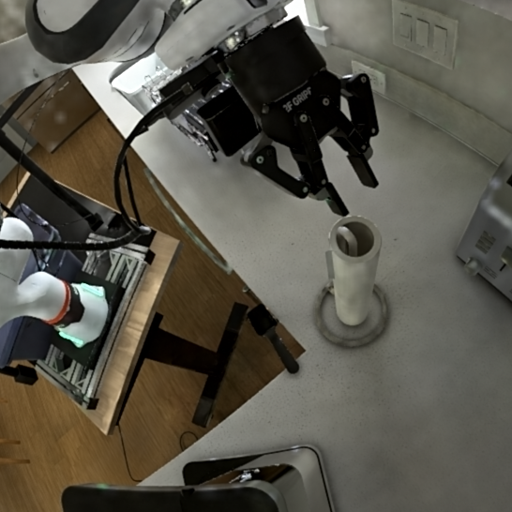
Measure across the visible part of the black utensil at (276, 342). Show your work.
Physical size: about 15.3 cm
Opposite edges: (253, 307), (297, 373)
Size in pixels = sqrt((297 - 253)^2 + (373 - 307)^2) = 79 px
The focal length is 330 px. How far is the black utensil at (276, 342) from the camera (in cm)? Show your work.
Depth = focal length * physical size / size in pixels = 330 * 15.3 / 79 = 63.9 cm
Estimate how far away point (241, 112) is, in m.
0.722
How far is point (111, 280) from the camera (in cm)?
89.8
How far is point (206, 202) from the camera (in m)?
0.827
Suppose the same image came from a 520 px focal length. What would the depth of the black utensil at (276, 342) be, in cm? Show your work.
Depth = focal length * physical size / size in pixels = 520 * 15.3 / 79 = 100.7 cm
